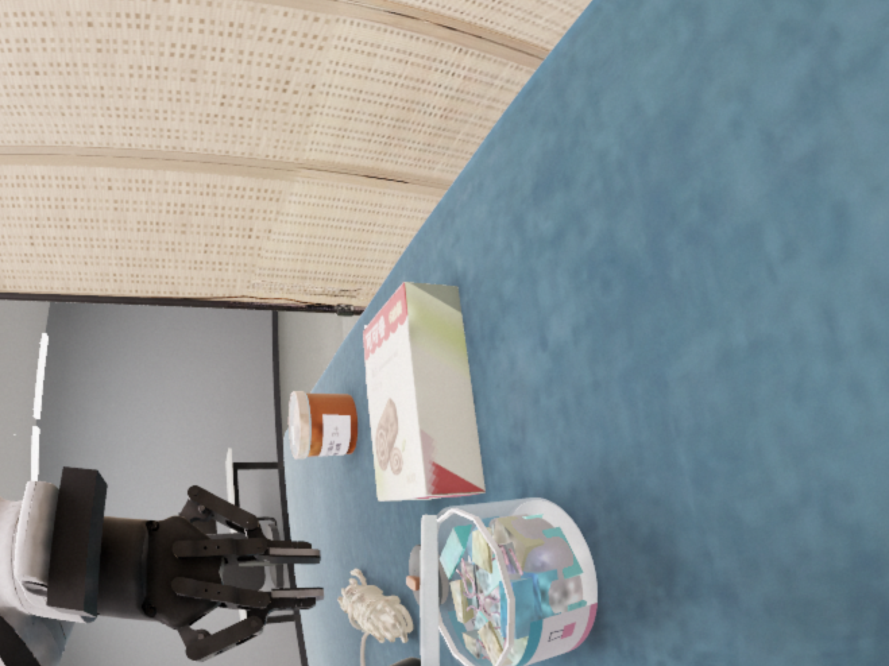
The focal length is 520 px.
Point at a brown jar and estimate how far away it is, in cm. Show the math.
Position in the image: (324, 441)
Edge pixels: (330, 393), (332, 455)
Apparent span = √((332 - 330)² + (455 - 393)²) = 62 px
True span ≈ 7.5 cm
Distance from the camera = focal length · true span / apparent span = 520 · 7.5 / 62 = 62.9 cm
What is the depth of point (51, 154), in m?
0.848
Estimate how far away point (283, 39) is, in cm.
71.7
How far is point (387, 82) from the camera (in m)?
0.860
